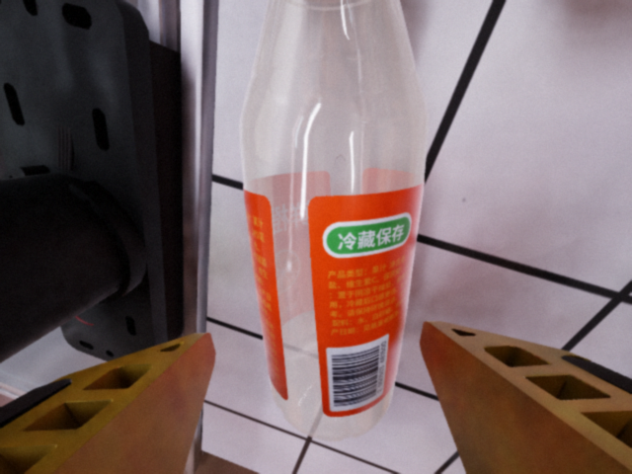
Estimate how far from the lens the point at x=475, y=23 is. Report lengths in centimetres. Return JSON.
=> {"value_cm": 7.9}
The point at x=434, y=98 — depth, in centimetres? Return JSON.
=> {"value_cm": 8.9}
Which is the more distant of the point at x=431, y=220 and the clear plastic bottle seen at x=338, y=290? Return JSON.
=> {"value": "point at x=431, y=220"}
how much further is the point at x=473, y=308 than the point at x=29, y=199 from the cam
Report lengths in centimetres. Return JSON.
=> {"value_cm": 3.5}
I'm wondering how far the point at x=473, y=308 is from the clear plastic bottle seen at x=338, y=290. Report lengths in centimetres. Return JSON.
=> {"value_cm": 9.8}
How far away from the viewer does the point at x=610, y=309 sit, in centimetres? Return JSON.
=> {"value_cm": 10.7}
